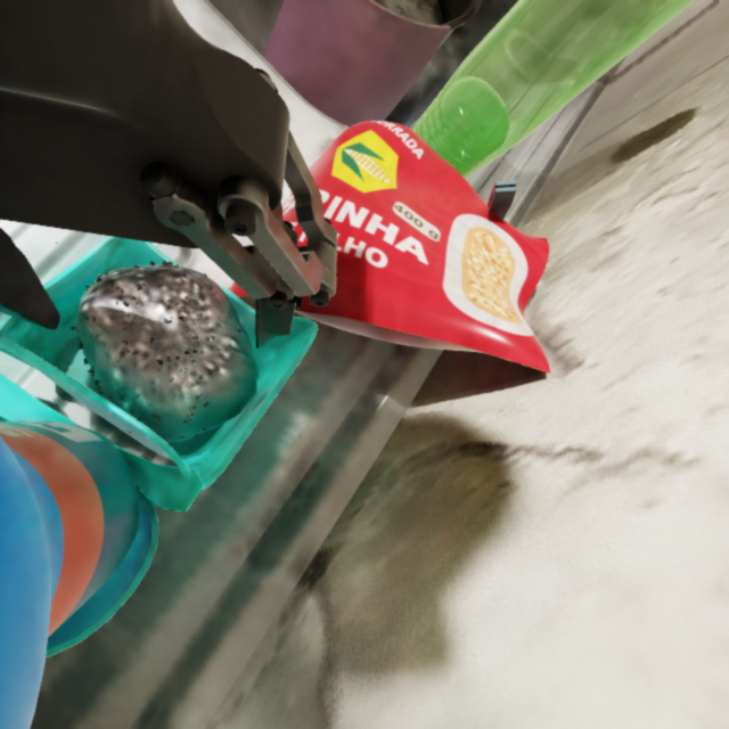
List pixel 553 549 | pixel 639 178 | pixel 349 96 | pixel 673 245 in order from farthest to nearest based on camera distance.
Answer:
pixel 349 96
pixel 639 178
pixel 673 245
pixel 553 549

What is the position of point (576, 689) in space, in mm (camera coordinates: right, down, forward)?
(46, 71, 91)

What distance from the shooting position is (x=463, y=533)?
0.15m

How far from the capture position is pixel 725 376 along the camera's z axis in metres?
0.12

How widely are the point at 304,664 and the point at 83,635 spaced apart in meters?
0.08

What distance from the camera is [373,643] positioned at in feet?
0.48

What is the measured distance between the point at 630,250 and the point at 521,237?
0.182 feet

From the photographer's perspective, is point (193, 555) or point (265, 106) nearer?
point (265, 106)

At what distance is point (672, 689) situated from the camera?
0.08 metres

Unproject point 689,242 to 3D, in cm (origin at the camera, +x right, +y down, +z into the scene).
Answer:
(12.9, -4.9, 16.5)

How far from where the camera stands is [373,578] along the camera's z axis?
17.0 cm

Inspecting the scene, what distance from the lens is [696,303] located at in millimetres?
140

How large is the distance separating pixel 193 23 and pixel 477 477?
33.3 centimetres

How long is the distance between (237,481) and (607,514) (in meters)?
0.18

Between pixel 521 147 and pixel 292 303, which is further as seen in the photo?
pixel 521 147

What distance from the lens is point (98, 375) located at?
17.8cm

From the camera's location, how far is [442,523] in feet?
0.53
